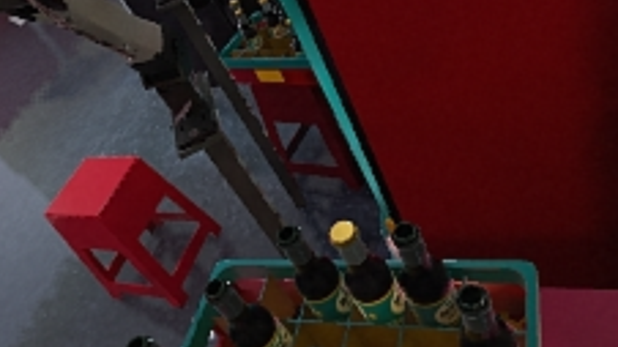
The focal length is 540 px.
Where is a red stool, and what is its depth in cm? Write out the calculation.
Position in the image: (124, 198)
Opposite edges: (70, 180), (185, 276)
Size in pixels = sqrt((185 - 70)^2 + (276 - 180)^2) = 150 px
Physical size: about 50.4 cm
Depth = focal length * physical size / size in pixels = 540 * 50.4 / 150 = 181.4 cm
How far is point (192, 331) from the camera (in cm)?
64.6
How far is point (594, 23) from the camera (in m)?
0.832
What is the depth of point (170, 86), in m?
0.881
